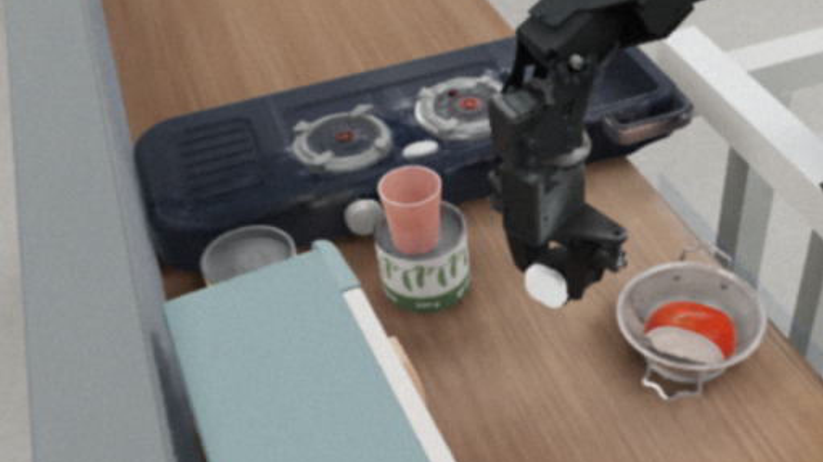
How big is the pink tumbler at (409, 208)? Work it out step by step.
True size ~ 6.1 cm
Endpoints: (409, 165), (409, 254)
Size in pixels = 254 - 165 = 89 px
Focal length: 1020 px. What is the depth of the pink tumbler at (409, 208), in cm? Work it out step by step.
Depth = focal length * true size / size in pixels = 1020 * 6.1 / 89 = 69.9 cm
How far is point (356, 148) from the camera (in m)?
0.808
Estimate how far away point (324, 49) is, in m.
1.018
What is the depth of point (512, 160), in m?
0.563
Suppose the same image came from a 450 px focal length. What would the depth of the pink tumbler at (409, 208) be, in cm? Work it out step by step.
Depth = focal length * true size / size in pixels = 450 * 6.1 / 89 = 30.8 cm
